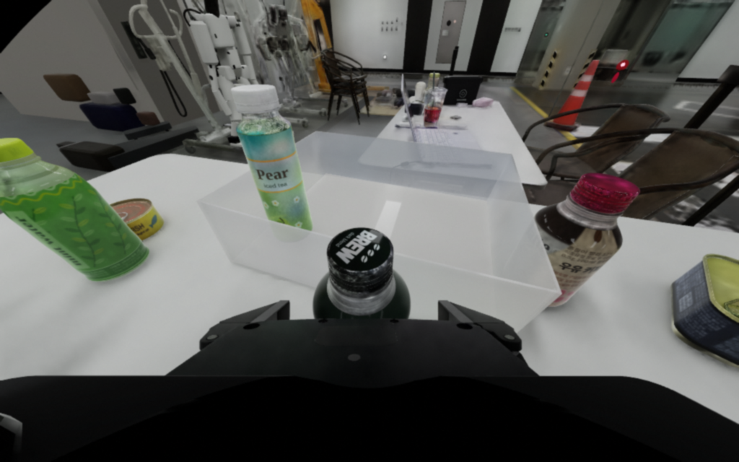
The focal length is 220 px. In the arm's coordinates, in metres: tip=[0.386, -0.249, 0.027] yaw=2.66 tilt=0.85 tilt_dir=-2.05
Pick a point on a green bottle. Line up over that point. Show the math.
Green bottle: pixel (92, 222)
Spot straight below the gripper: (365, 348)
Offset right in the picture: about -0.284 m
Offset up in the picture: about 0.096 m
Picture right, in the arm's axes = (cos(yaw), sin(yaw)) = (cos(2.66), sin(2.66)) = (-0.886, 0.463)
Picture up, in the arm's axes = (-sin(yaw), cos(yaw)) = (-0.463, -0.886)
Move = offset right * picture right + offset up * picture up = -0.284 * (-0.886, 0.463) + 0.096 * (-0.463, -0.886) = (0.207, -0.217) m
New position = tip + move = (0.386, -0.249) + (0.207, -0.217) = (0.593, -0.466) m
Length of the move = sqrt(0.207^2 + (-0.217)^2) = 0.300 m
Already lined up (within 0.02 m)? 0.300 >= 0.02, so no
